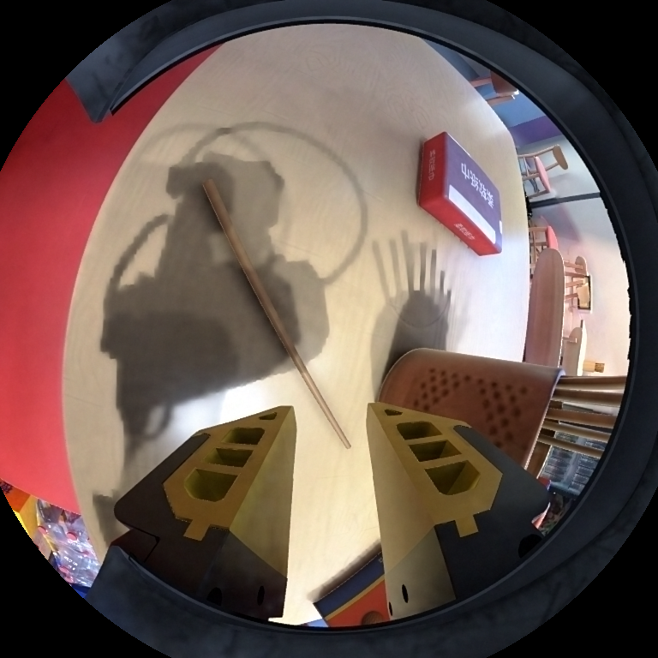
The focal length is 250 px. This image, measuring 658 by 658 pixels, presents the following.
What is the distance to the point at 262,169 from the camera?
0.148 metres

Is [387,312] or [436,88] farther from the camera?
[436,88]

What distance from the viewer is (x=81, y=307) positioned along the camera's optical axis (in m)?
0.100

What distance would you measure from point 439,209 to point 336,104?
14.4 centimetres

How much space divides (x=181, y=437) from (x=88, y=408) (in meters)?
0.068

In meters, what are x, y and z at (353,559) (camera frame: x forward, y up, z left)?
(0.215, -0.281, -0.030)

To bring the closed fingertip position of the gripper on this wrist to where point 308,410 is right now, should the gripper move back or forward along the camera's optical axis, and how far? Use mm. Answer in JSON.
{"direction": "forward", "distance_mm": 83}

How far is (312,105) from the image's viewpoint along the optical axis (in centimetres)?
15.9

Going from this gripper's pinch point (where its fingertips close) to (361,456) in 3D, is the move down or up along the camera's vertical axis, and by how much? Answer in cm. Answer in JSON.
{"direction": "down", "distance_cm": 8.0}

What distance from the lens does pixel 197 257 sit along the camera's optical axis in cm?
13.5

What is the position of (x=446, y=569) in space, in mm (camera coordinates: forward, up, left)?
(22, -35, -17)

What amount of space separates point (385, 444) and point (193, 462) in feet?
0.165

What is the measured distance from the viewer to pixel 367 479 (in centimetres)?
21.0

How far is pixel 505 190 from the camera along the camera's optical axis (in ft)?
1.111

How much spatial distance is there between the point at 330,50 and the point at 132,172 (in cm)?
25.9

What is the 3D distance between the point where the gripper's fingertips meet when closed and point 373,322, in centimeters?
11.8

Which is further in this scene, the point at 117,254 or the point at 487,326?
the point at 487,326

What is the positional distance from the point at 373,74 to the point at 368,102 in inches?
2.72

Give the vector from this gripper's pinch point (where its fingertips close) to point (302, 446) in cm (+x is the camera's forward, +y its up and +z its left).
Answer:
(8.2, -5.6, 2.1)

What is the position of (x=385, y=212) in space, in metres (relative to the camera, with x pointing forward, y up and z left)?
(0.200, 0.102, -0.050)

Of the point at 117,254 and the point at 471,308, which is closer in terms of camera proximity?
the point at 117,254

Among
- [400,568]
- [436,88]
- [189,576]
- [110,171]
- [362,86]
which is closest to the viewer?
[189,576]

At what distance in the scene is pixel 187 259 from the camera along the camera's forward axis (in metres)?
0.132

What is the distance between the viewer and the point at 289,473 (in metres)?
0.075

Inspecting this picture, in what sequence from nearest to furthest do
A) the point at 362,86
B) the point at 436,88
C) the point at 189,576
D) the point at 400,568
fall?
the point at 189,576 → the point at 400,568 → the point at 362,86 → the point at 436,88

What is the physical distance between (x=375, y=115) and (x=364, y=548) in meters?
0.490

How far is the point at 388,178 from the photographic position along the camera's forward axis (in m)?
0.201
